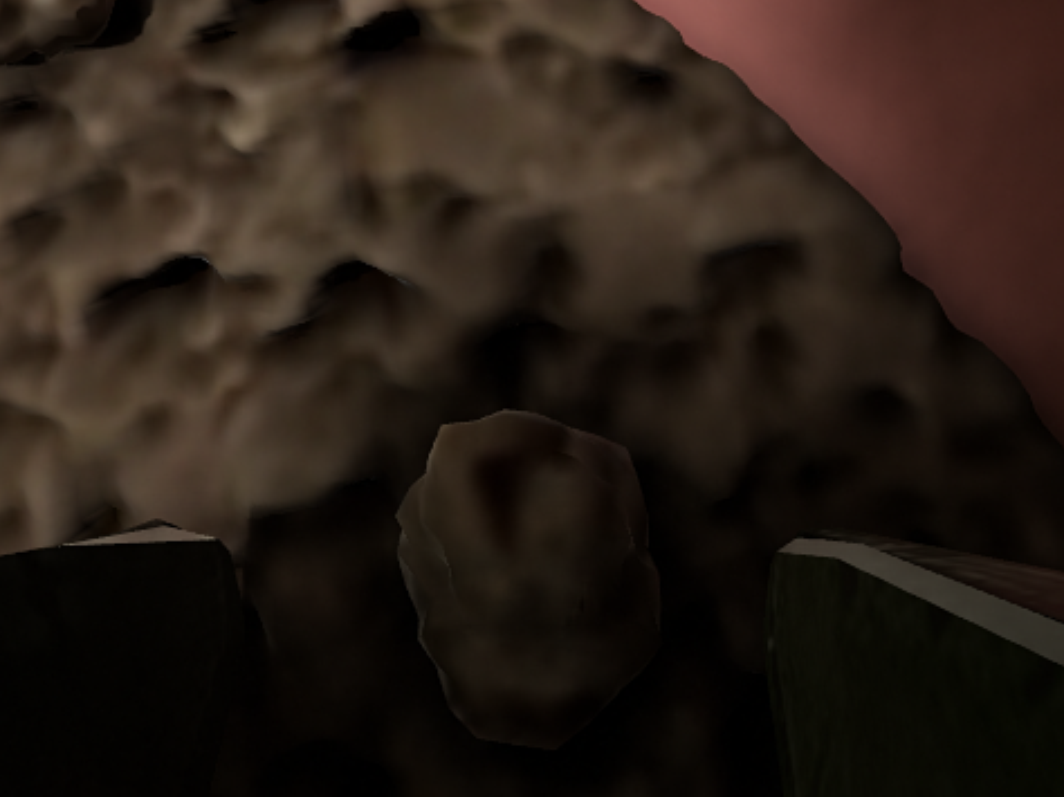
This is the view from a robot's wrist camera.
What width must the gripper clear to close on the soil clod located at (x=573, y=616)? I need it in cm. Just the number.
1.8
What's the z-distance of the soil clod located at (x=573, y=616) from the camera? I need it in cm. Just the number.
8.1
